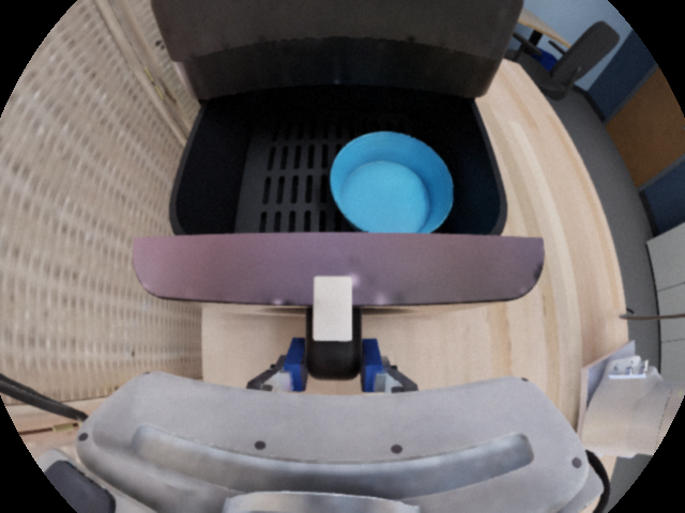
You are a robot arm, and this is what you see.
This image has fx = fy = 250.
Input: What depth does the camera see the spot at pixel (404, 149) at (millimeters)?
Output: The camera is 250 mm from the spot at pixel (404, 149).
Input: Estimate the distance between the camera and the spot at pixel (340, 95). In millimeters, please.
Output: It's 275 mm away.
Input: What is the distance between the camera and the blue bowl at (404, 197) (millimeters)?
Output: Somewhere near 263 mm.
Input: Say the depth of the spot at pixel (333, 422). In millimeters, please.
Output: The camera is 80 mm from the spot at pixel (333, 422).
